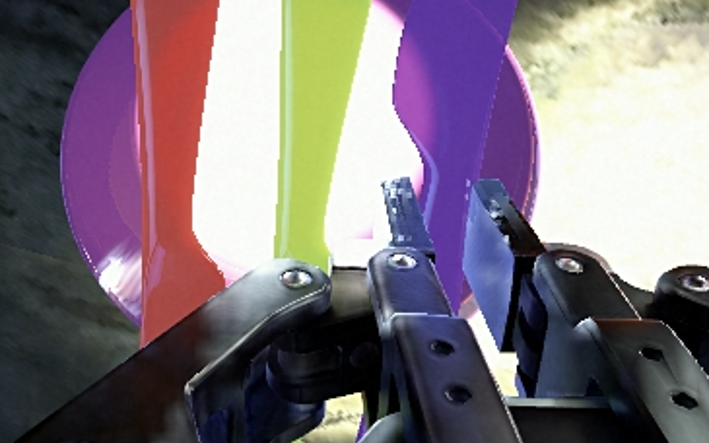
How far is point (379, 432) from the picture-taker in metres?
0.10

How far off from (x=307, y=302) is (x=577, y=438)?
0.04 meters

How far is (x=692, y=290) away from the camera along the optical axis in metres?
0.12

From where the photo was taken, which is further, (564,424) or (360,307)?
(360,307)

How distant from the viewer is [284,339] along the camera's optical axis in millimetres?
119

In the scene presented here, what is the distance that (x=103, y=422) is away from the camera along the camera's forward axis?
8.8cm

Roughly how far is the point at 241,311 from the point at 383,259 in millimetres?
28

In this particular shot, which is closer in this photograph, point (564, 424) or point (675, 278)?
point (564, 424)

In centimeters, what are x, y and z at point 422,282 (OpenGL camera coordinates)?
(1.1, -1.0, -12.2)

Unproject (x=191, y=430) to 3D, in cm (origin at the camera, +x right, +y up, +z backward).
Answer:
(-1.9, -2.5, -8.8)

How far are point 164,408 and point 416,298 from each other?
0.04 metres

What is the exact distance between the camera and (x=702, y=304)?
12.2 centimetres

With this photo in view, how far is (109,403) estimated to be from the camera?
91 millimetres

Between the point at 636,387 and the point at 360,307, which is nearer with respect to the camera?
the point at 636,387

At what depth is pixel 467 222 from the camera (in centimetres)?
16.9

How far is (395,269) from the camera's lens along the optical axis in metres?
0.12

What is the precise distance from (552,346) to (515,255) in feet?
0.07
